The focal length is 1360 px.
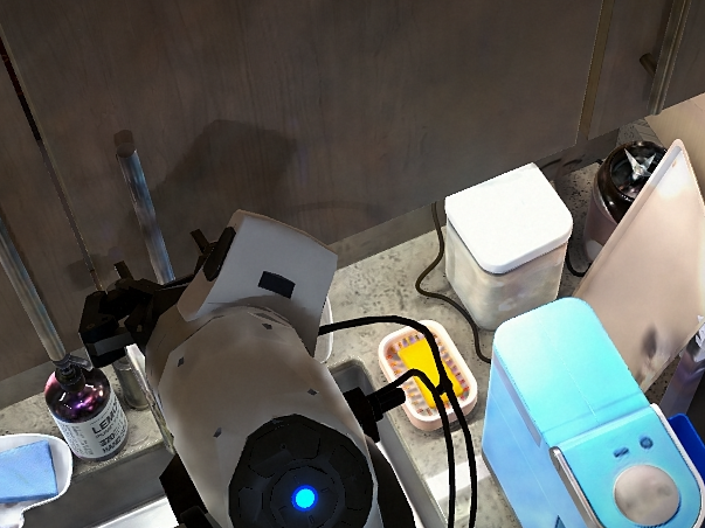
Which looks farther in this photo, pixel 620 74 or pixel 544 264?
pixel 544 264

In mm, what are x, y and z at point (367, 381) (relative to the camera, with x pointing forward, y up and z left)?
(1713, -148, -19)

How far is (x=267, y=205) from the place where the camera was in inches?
39.27

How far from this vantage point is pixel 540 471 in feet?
4.503

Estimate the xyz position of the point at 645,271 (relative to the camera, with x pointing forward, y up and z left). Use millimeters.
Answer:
(1525, -9, -329)

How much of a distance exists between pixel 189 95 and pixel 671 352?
78.7cm

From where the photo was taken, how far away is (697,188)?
1.394 m

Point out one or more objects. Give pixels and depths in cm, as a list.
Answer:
- blue sponge [32,459]: 160.2 cm
- lemon hand soap bottle [78,403]: 151.5 cm

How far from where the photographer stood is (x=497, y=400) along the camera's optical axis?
1436 millimetres

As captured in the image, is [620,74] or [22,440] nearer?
[620,74]

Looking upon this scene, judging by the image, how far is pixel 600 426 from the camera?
4.289 ft

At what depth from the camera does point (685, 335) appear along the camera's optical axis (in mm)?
1440

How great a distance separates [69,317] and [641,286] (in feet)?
2.477

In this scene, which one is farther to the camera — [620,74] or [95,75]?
[620,74]

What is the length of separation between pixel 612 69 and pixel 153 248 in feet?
1.263

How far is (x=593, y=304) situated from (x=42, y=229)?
911 millimetres

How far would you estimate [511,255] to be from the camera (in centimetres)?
154.7

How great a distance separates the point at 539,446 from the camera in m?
1.339
